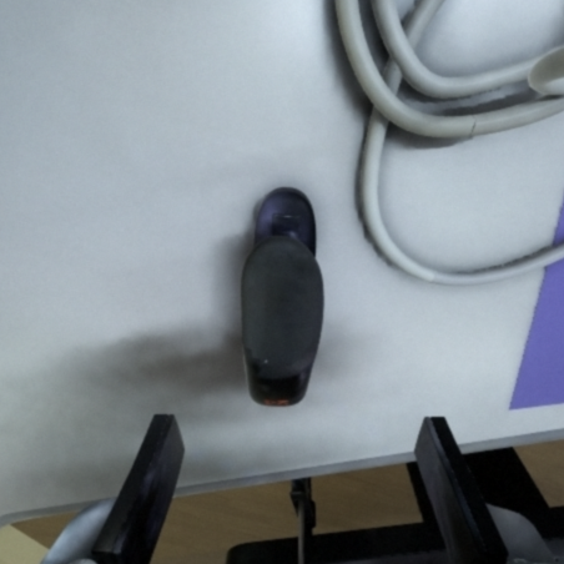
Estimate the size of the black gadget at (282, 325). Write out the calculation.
True size ~ 12.0 cm
Endpoints: (282, 187), (282, 406)
Size in the image = 406 - 187 = 219 px
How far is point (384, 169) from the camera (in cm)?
16.0
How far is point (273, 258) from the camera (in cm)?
11.8
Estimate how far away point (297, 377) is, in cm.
15.8
